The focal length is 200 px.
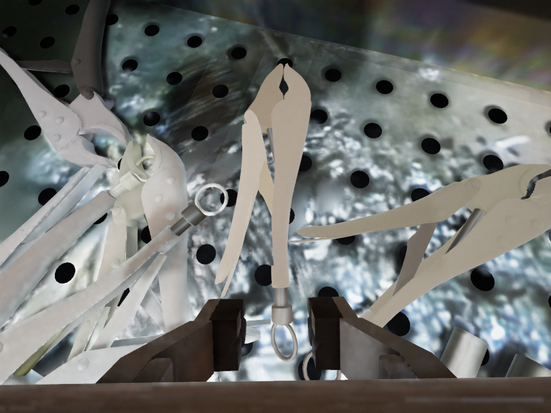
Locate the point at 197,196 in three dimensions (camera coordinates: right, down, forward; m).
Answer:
(-0.058, -0.008, 0.146)

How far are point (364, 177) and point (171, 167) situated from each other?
19.9 centimetres

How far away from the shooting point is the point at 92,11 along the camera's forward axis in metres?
0.203

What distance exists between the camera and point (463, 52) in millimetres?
179

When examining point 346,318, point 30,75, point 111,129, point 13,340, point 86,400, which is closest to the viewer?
point 86,400

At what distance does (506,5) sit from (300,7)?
0.518ft

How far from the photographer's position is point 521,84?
7.41 inches

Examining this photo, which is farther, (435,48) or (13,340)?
(435,48)

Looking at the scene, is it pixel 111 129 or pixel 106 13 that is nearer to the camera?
pixel 111 129

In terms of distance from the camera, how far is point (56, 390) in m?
0.033

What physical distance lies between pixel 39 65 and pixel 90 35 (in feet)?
0.190

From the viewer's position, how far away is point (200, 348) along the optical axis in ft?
0.201

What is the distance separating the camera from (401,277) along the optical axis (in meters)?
0.140

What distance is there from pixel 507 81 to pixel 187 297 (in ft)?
1.141

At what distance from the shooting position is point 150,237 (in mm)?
217

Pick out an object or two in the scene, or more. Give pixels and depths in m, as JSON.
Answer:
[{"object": "pale grey pliers", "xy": [79, 125], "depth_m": 0.174}, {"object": "heaped pliers", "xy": [18, 280], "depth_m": 0.141}, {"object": "locking pliers", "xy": [287, 131], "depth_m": 0.167}]

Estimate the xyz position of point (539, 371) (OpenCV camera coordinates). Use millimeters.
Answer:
(159, 99, 118)

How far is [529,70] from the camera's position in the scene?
177mm
